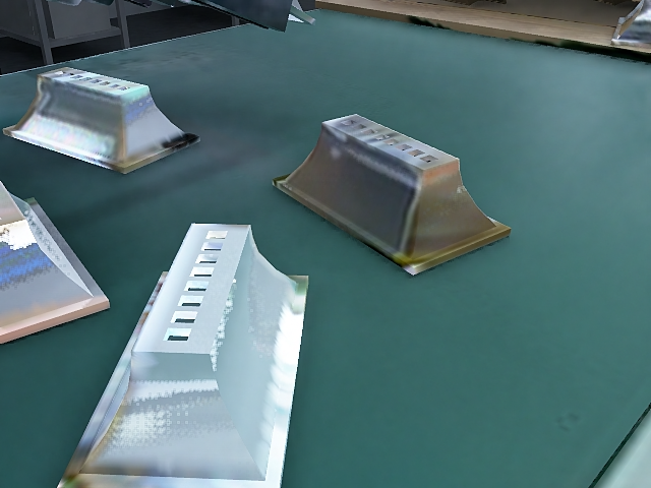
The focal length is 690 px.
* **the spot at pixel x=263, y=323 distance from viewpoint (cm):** 13.3
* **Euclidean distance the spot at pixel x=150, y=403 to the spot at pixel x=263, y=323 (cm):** 3.1
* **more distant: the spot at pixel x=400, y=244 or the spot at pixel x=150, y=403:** spot at pixel x=400, y=244
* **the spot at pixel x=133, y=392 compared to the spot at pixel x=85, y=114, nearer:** spot at pixel x=133, y=392
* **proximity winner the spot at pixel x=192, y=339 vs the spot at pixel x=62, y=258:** spot at pixel x=192, y=339
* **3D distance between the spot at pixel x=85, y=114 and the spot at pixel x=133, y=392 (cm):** 14.6
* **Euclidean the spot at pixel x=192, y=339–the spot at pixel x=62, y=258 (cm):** 6.8
